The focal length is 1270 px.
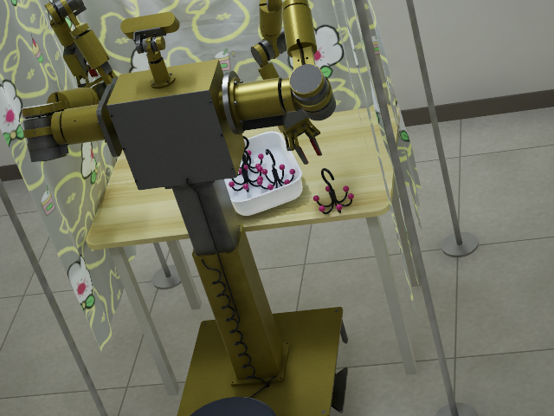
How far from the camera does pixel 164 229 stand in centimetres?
404.3

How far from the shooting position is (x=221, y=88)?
3.491 meters

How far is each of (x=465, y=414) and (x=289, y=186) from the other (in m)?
0.937

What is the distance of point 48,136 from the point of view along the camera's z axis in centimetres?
360.4

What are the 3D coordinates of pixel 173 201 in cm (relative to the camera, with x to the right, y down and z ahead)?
(-34.0, -2.1, 415.9)

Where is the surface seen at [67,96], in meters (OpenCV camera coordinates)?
(-0.612, -0.326, 3.707)

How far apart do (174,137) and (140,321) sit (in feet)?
3.371

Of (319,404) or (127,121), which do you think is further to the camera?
(319,404)

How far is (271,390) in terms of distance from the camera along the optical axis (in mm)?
3995

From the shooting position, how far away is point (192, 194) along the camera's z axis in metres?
3.633

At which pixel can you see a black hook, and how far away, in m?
(244, 186), 4.045 m

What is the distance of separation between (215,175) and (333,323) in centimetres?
86.0

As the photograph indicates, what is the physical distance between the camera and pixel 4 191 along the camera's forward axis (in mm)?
3745

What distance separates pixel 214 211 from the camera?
3660 millimetres

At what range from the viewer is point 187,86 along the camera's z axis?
343.3 centimetres

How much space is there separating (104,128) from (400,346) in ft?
4.381

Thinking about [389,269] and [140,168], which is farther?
[389,269]

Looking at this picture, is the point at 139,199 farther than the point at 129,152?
Yes
